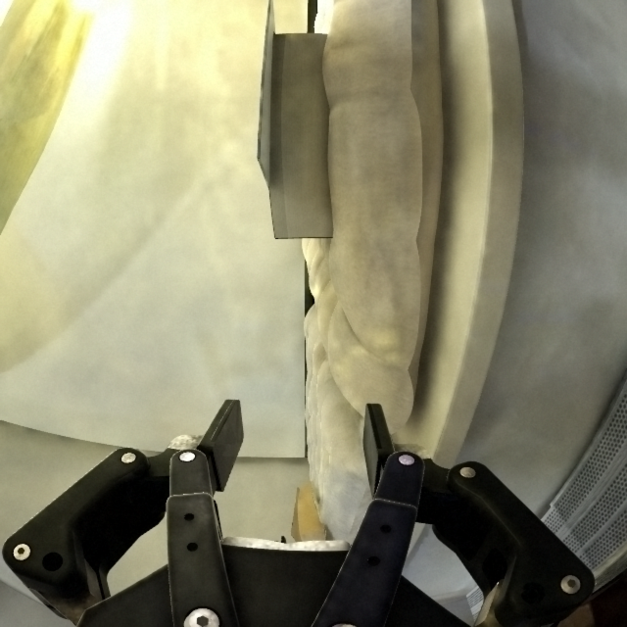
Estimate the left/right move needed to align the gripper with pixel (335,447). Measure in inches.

Right by 1 inch

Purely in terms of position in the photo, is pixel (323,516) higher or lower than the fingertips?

Lower

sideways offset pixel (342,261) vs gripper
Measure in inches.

Right by 1 inch

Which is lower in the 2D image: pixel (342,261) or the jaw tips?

The jaw tips

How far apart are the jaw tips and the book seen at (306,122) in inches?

7 inches

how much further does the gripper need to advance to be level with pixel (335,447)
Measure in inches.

5 inches

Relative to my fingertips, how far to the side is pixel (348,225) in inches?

Right by 1 inch

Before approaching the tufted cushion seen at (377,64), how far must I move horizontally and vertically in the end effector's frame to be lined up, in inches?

Right by 1 inch, then up by 7 inches

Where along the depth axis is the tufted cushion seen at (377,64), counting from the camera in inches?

5 inches

